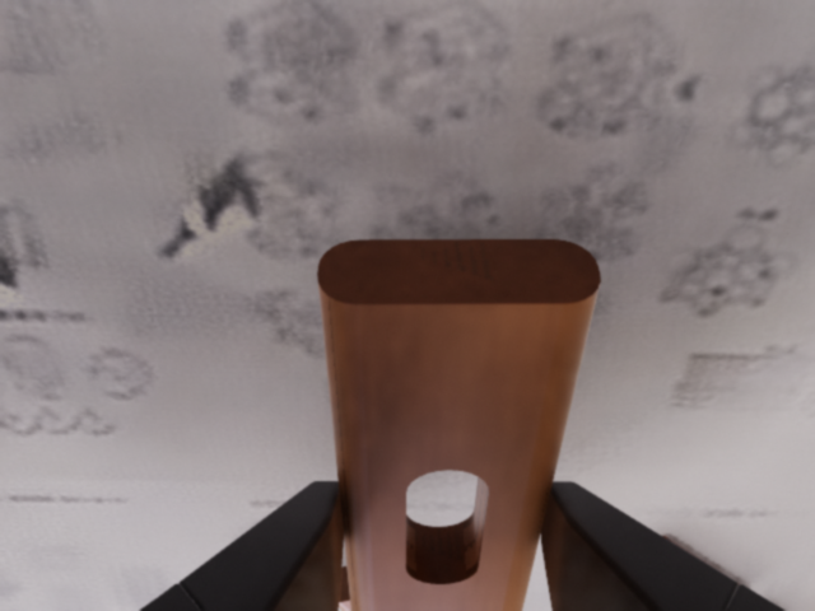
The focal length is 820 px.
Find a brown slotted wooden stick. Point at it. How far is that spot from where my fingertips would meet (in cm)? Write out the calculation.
Where the fingertips would meet: at (454, 502), depth ≈ 11.5 cm
Brown slotted wooden stick: at (408, 355), depth ≈ 8.6 cm
Forward = object depth − fingertip depth = 8.6 − 11.5 = -2.9 cm
Right of the fingertips ≈ -0.7 cm
Down from the fingertips ≈ -2.2 cm
Distance = √(forward² + right² + down²) = √((-2.9)² + (-0.7)² + (-2.2)²) = 3.7 cm
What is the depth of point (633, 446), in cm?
16.7
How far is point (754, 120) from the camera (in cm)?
11.2
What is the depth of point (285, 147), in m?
0.114
